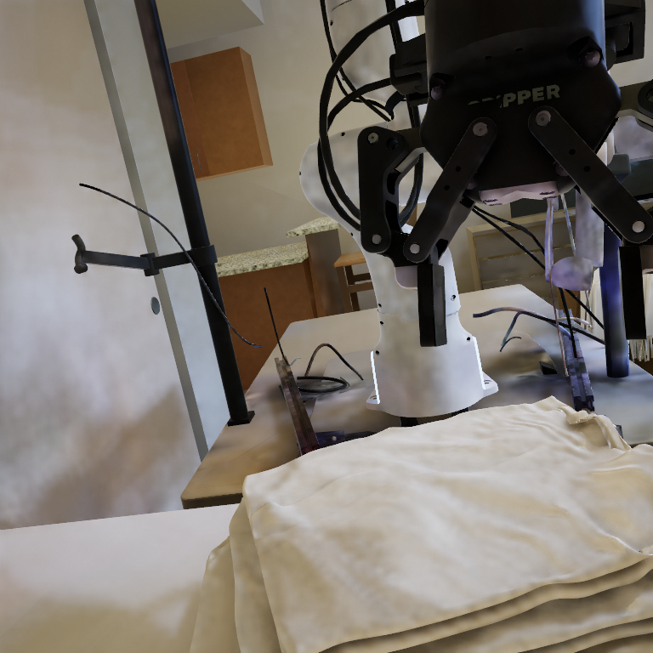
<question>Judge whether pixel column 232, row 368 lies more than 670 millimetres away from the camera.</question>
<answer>Yes</answer>
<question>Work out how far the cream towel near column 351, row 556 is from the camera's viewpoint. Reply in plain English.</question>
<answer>Its depth is about 344 millimetres.</answer>
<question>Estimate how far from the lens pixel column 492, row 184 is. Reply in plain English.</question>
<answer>Close to 262 millimetres.</answer>
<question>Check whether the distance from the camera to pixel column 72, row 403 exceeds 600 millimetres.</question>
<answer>Yes</answer>
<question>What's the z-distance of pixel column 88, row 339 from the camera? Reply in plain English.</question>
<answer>Close to 1516 millimetres.</answer>
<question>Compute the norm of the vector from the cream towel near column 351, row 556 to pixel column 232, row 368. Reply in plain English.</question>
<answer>It comes to 715 millimetres.</answer>
